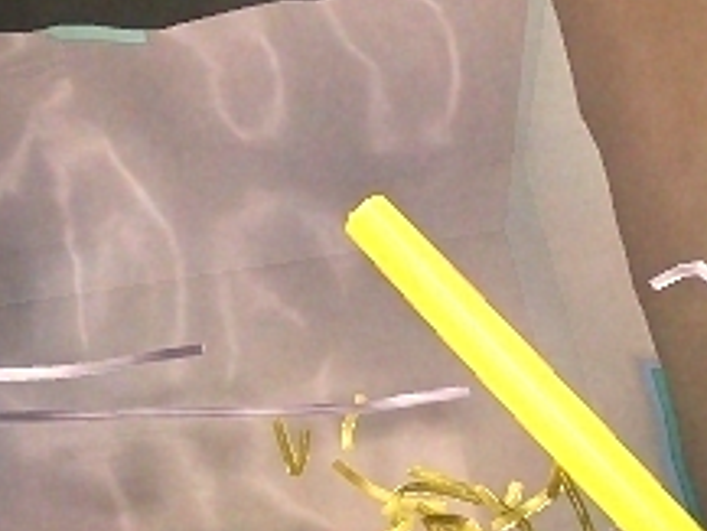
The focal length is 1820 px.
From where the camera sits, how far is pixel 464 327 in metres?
0.478

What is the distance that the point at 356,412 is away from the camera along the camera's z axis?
0.822 m

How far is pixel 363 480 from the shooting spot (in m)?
0.815

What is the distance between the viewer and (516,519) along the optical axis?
799mm

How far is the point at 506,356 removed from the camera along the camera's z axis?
18.55 inches
